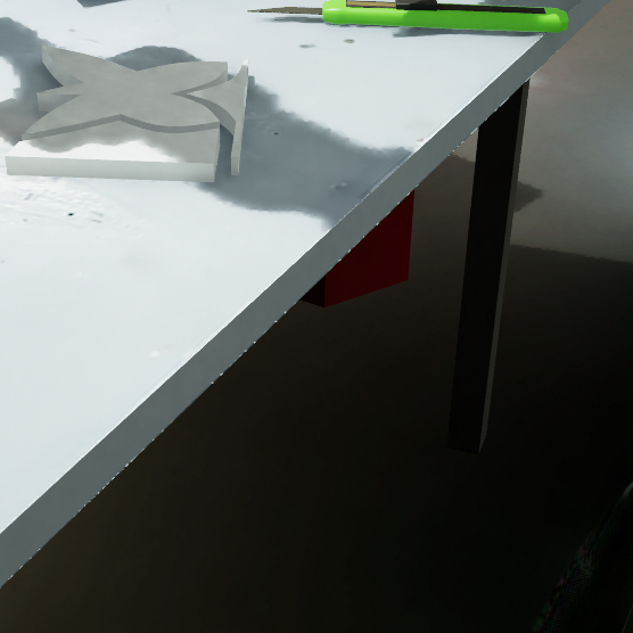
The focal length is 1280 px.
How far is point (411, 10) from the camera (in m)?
0.671
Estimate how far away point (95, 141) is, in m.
0.534
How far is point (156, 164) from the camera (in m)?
0.525
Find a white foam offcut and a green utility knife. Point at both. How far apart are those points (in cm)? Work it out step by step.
White foam offcut: pixel (222, 97), depth: about 57.5 cm
Green utility knife: pixel (416, 13), depth: about 67.0 cm
Difference in the image plane: about 10.1 cm
Depth difference = 67.0 - 57.5 = 9.5 cm
Straight-line distance = sqrt(difference in the image plane^2 + depth difference^2) = sqrt(10.1^2 + 9.5^2) = 13.9 cm
